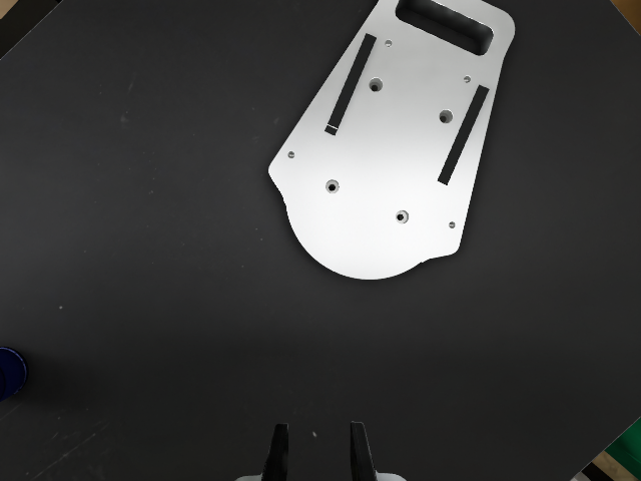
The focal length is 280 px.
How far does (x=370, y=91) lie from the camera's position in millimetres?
257

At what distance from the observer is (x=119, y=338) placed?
0.916 feet

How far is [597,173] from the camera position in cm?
28.3

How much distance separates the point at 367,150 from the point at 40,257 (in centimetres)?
33.0

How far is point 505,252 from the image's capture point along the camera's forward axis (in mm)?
284

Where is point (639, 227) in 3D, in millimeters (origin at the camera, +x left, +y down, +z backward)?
(-321, -13, -285)

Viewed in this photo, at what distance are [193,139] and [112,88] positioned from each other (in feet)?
0.30

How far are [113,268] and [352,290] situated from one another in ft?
0.77

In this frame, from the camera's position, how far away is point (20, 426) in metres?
0.28

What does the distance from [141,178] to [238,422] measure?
0.852 feet

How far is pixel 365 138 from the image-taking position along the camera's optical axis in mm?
258

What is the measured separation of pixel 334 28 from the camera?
0.898 ft

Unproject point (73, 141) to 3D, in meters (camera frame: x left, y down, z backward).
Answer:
(0.238, -0.095, -0.272)

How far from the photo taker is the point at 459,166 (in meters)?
0.26
